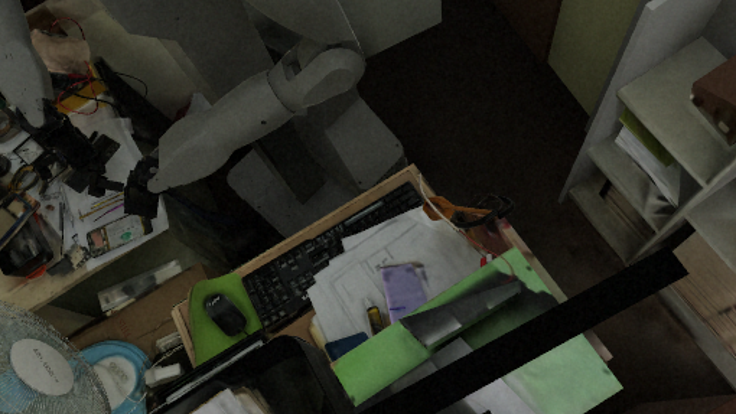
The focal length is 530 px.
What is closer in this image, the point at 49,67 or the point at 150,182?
the point at 150,182

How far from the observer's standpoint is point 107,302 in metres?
1.57

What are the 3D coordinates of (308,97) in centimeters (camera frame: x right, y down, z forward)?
(-10.8, -20.1, 99.1)

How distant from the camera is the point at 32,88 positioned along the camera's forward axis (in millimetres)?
1195

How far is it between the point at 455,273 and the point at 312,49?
0.53 m

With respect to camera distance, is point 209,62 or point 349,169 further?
point 349,169

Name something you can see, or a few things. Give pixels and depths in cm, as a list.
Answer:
- opened smartphone [130, 228]: 139.6 cm
- long black bar [446, 400]: 44.5 cm
- black office equipment [296, 387]: 90.5 cm
- papers [399, 245]: 115.4 cm

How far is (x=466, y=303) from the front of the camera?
82.7cm

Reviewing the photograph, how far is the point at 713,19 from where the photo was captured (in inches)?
49.99

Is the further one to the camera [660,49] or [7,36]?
[660,49]

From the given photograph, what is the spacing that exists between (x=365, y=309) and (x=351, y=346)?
0.265 feet

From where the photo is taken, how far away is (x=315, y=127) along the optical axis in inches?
69.43

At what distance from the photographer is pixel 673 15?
1.13m

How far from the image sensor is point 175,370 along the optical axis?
137.5cm

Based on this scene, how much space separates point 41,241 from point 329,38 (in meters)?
0.95

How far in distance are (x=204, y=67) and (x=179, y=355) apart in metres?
0.75

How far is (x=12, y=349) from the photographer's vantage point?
1.08 m

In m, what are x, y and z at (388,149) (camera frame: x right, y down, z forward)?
(0.072, -0.193, 1.791)
